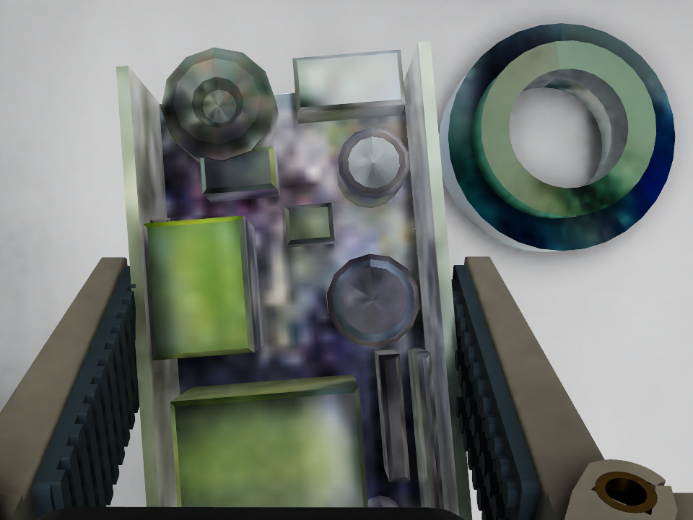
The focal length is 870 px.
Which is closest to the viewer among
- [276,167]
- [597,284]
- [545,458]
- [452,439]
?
[545,458]

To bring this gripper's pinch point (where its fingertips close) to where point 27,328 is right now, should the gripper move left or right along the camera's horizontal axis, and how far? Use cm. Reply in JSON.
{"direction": "left", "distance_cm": 8.9}

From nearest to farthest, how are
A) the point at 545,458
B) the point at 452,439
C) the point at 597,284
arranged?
the point at 545,458 → the point at 452,439 → the point at 597,284

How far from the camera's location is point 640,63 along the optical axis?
0.253 metres

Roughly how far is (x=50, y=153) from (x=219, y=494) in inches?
6.45

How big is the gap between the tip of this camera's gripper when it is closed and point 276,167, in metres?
0.026

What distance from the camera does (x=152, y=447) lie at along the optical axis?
0.136 m

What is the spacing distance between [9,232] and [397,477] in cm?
16.9

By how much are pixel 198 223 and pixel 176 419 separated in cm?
3.1

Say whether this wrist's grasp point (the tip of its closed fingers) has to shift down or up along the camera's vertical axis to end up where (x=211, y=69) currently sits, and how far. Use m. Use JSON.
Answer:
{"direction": "up", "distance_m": 0.040}

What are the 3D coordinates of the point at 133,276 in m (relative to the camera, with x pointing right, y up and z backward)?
(-0.034, -0.003, -0.137)

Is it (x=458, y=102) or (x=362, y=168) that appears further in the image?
(x=458, y=102)

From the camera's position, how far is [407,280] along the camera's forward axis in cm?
14.2

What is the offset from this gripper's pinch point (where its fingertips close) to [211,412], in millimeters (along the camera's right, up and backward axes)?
(-13, -16, 16)

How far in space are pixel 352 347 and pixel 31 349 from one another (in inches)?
5.63

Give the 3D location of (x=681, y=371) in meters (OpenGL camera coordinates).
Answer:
(0.104, -0.035, -0.273)

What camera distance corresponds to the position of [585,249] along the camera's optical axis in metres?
0.272

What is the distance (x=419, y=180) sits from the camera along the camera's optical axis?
15.3cm

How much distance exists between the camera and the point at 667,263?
0.896 ft

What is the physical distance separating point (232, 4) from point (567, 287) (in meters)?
0.136

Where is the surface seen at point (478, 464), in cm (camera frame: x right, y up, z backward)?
(1.9, -2.9, -12.3)

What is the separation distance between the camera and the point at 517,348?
0.397 feet

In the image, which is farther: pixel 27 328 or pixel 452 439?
pixel 27 328

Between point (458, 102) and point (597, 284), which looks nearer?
point (458, 102)

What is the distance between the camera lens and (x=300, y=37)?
0.881ft

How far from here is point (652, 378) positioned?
273 millimetres
